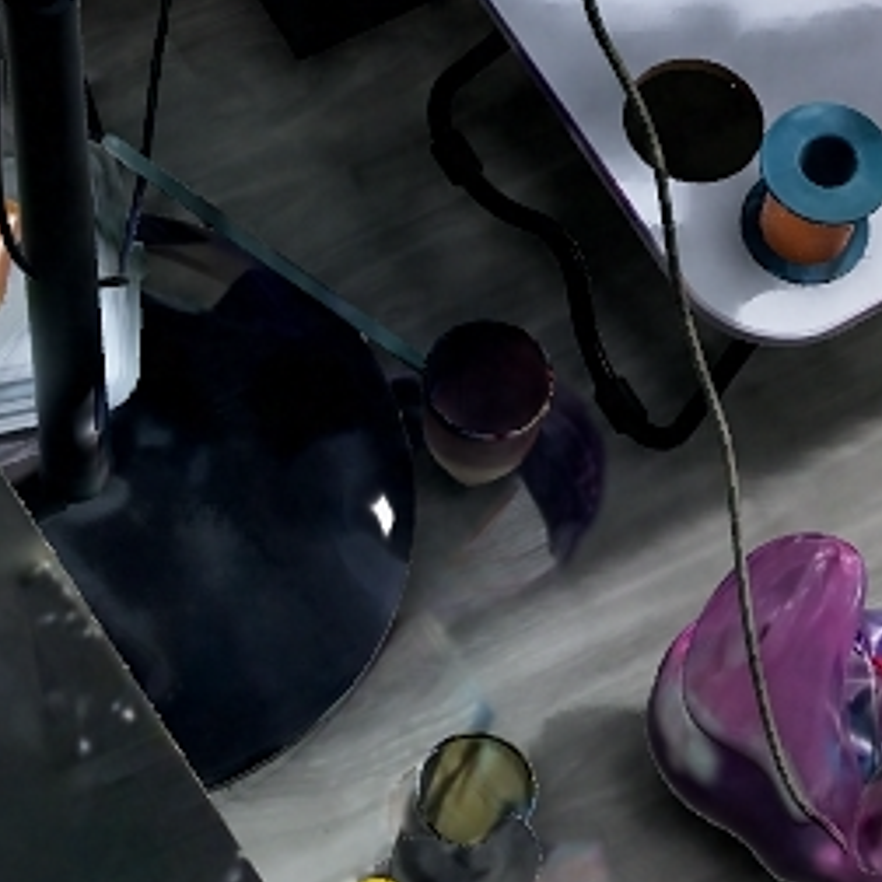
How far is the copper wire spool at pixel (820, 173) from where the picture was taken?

Approximately 5.8 feet

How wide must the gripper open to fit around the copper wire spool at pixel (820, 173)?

Approximately 0.2 feet

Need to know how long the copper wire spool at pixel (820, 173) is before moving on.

Approximately 0.4 feet

